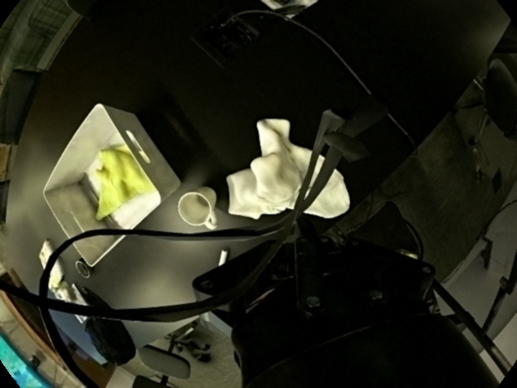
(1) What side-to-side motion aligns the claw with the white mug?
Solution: About 20.9 centimeters left.
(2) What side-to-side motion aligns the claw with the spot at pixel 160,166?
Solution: About 28.8 centimeters left.
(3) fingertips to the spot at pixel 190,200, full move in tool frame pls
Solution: The gripper should go 22.2 centimeters left, 8.5 centimeters down and 35.0 centimeters forward.
